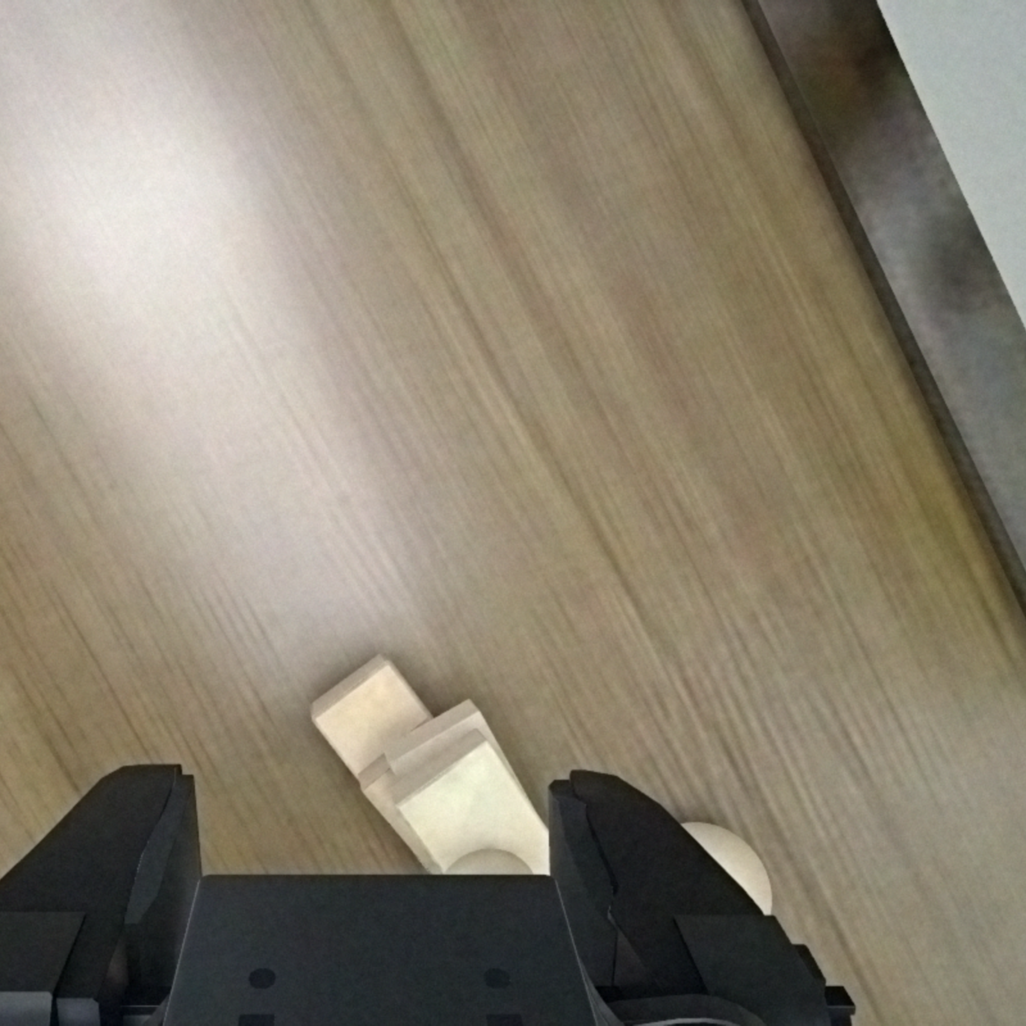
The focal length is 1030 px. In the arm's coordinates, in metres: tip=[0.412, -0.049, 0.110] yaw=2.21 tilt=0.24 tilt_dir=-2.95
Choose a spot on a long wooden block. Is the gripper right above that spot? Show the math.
Long wooden block: pixel (381, 693)
Going straight down, the gripper lands at: (310, 618)
Gap right in the image ~ 0.021 m
Gap up in the image ~ -0.021 m
Image right, in the arm's axes = (cos(yaw), sin(yaw)) = (cos(2.21), sin(2.21)) = (-0.597, 0.803)
Image up, in the arm's axes = (-sin(yaw), cos(yaw)) = (-0.803, -0.597)
Move = gap right * image right + gap up * image up = 0.021 * (-0.597, 0.803) + (-0.021) * (-0.803, -0.597) = (0.004, 0.029) m
New position = tip + move = (0.412, -0.049) + (0.004, 0.029) = (0.416, -0.020) m
Length of the move = sqrt(0.004**2 + 0.029**2) = 0.029 m
Lined up (within 0.02 m)? 0.029 >= 0.02, so no
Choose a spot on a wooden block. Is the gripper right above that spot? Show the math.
Wooden block: pixel (479, 799)
Going straight down, the gripper lands at: (310, 618)
Gap right in the image ~ 0.042 m
Gap up in the image ~ -0.040 m
Image right, in the arm's axes = (cos(yaw), sin(yaw)) = (cos(2.21), sin(2.21)) = (-0.597, 0.803)
Image up, in the arm's axes = (-sin(yaw), cos(yaw)) = (-0.803, -0.597)
Move = gap right * image right + gap up * image up = 0.042 * (-0.597, 0.803) + (-0.040) * (-0.803, -0.597) = (0.007, 0.058) m
New position = tip + move = (0.412, -0.049) + (0.007, 0.058) = (0.419, 0.009) m
Length of the move = sqrt(0.007**2 + 0.058**2) = 0.058 m
Lined up (within 0.02 m)? 0.058 >= 0.02, so no
